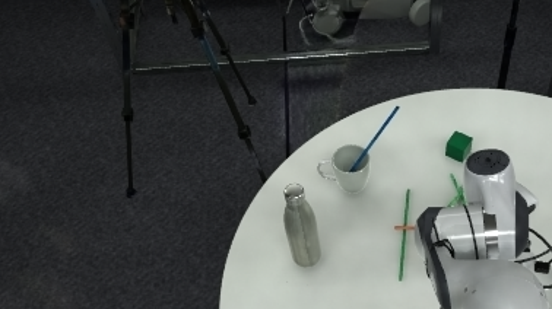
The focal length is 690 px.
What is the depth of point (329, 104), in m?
2.859
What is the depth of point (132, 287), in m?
2.382
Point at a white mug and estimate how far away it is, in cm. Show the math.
Location: (357, 177)
Opposite edges: (337, 181), (360, 145)
Size in pixels = sqrt((360 - 337)^2 + (181 - 145)^2) = 43 px
Actual size ≈ 10.3 cm
Depth = focal length * actual size / size in pixels = 690 * 10.3 / 43 = 165.3 cm
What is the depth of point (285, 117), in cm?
280.2
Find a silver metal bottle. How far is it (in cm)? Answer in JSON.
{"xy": [304, 229], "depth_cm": 143.1}
